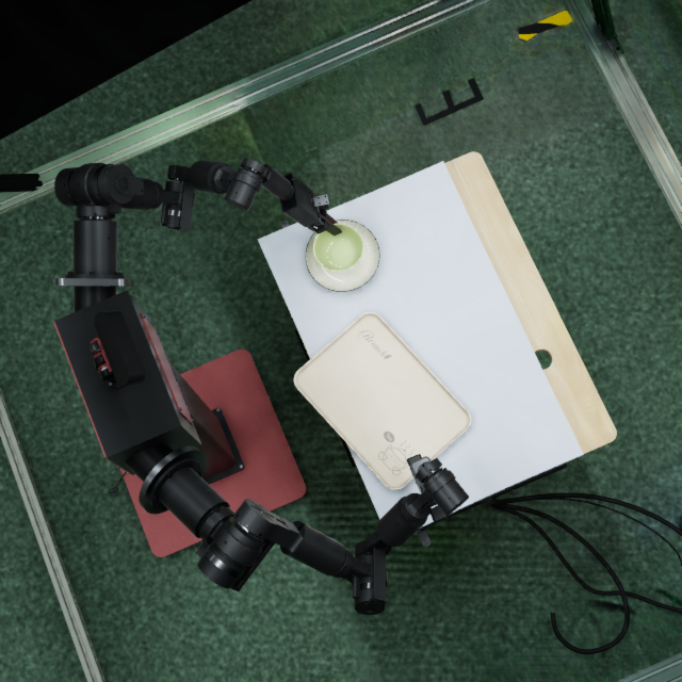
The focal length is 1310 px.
**Question:** From where this photo was taken, how far away is the green ceramic bowl at (347, 249)? A rough figure will do. Don't use digits.
**Answer:** three hundred twenty centimetres

**Question:** Pick the nearer of pixel (97, 225) and pixel (669, 128).
**Answer:** pixel (97, 225)

**Question:** i need the depth for the beige plastic serving tray at (340, 384)
A rough figure will do. Don't use digits.
**Answer:** three hundred sixteen centimetres

